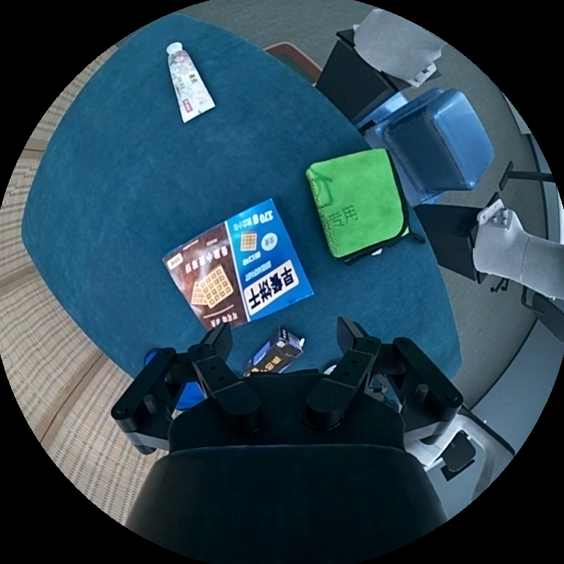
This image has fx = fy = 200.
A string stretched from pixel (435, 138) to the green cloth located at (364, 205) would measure 25.7 cm.
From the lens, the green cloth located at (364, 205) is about 25.4 cm away.
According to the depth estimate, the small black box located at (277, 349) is 31.1 cm from the camera.
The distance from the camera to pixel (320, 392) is 5.7 cm.
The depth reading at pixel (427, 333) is 38.4 cm.
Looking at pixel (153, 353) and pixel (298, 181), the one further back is pixel (153, 353).
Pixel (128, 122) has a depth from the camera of 19.0 cm.
